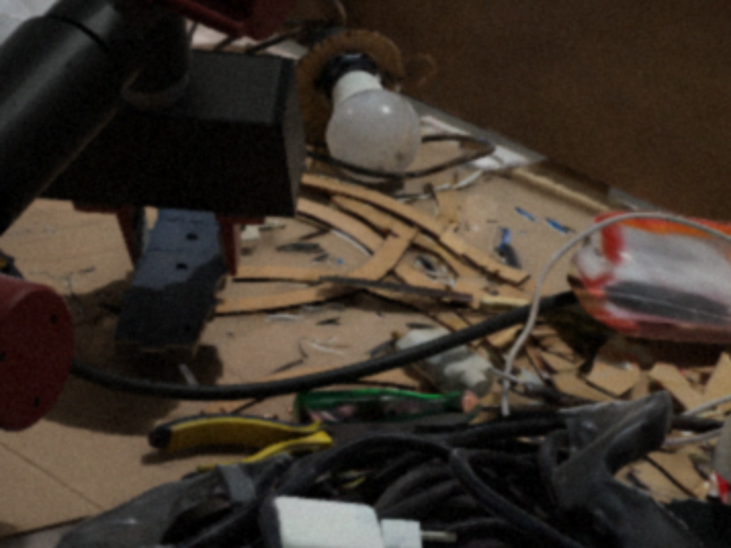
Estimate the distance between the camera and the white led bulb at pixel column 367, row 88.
about 2.10 m
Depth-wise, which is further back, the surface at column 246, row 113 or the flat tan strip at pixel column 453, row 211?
the flat tan strip at pixel column 453, row 211
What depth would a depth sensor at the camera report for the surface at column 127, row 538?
about 1.71 m
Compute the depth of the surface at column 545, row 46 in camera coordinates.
about 2.15 m
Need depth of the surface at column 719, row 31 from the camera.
about 2.08 m
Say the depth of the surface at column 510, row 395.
about 1.90 m
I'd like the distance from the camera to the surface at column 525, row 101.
about 2.15 m
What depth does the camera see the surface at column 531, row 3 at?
about 2.15 m
